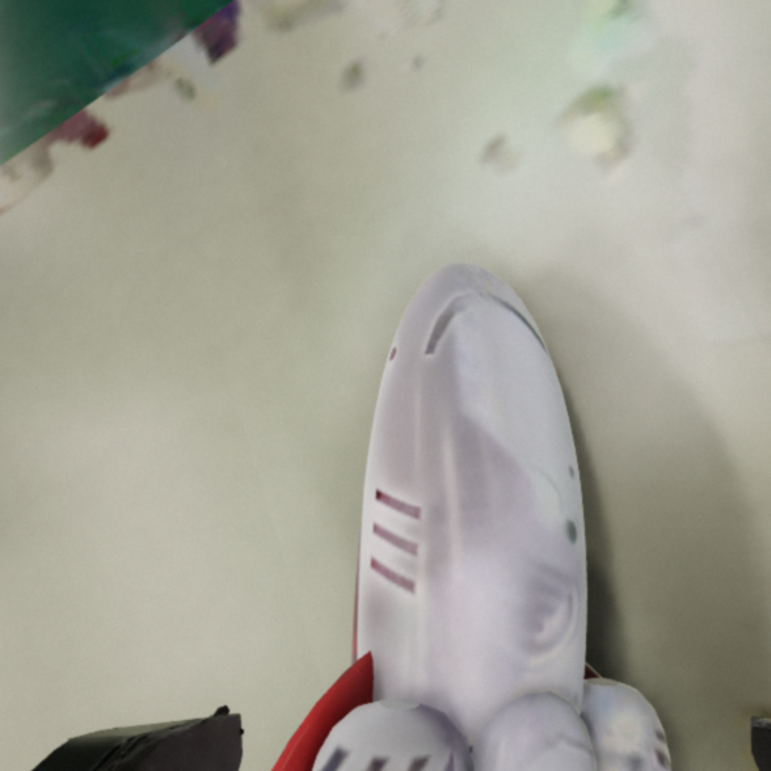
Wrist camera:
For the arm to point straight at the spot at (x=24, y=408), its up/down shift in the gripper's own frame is 50 millimeters up.
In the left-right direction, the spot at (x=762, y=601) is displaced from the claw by 75 millimeters to the right.
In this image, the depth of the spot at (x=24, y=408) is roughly 253 millimeters.
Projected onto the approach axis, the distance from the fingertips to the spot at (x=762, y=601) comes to 65 millimeters.
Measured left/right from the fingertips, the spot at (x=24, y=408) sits 182 millimeters to the left.
